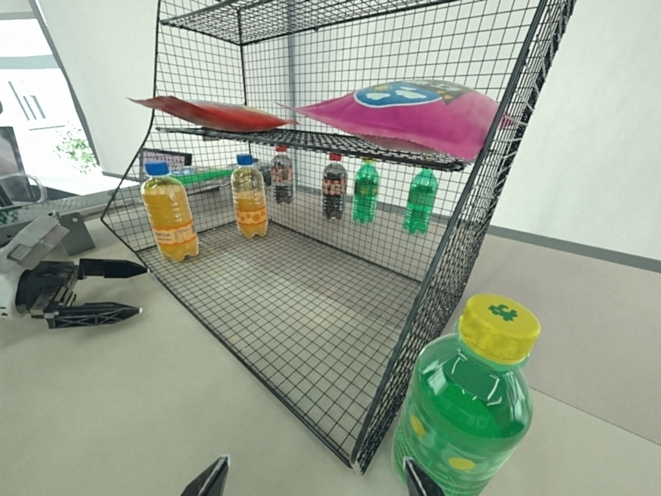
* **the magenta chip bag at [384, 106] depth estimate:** 16.9 centimetres.
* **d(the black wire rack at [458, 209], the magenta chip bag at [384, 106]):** 8.6 centimetres.
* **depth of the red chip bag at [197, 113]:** 32.4 centimetres.
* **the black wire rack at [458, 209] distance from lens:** 14.2 centimetres.
